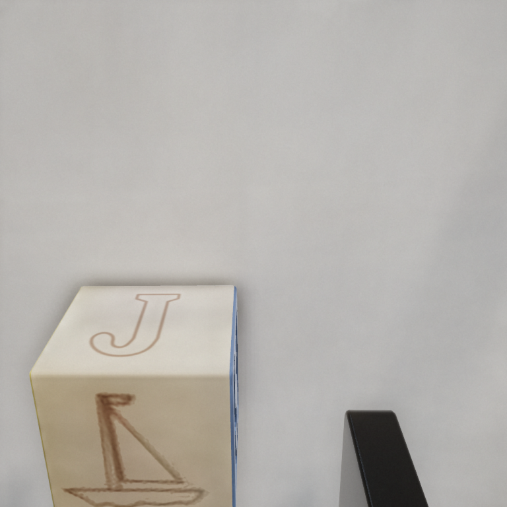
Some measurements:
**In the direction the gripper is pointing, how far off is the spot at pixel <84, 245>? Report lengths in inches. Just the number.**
1.1

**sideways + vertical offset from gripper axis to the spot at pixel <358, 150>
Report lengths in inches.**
1.4 to the right, 1.6 up

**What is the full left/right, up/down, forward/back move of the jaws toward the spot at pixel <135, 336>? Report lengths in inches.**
0.1 to the left, 0.6 up, 0.3 forward

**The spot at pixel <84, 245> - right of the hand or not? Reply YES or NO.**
NO

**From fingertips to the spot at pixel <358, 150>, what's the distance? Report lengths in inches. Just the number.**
2.4

